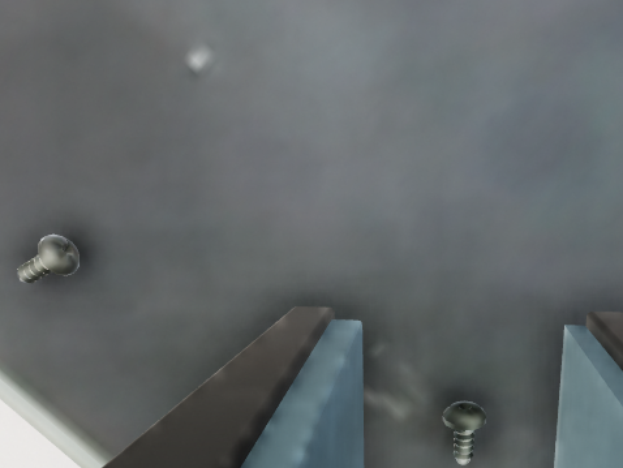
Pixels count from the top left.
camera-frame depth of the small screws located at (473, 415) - 7.5 cm
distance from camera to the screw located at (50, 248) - 8.2 cm
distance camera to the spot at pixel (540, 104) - 7.4 cm
